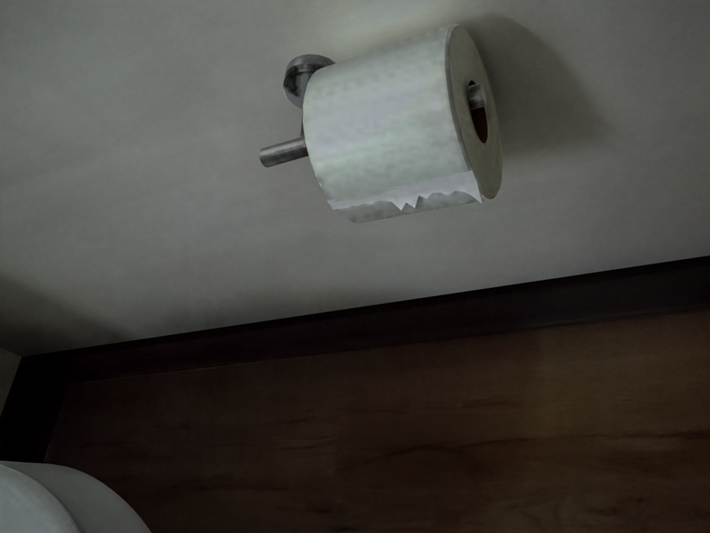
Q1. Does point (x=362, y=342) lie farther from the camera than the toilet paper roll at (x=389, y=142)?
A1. yes

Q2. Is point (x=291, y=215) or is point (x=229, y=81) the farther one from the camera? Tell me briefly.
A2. It's point (x=291, y=215).

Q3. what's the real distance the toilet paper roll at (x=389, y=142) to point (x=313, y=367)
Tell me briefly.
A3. Best guess: 658 mm.

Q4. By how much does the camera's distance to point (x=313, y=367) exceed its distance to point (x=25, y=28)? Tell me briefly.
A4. Close to 517 mm.

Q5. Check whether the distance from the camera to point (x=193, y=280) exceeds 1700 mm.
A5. no

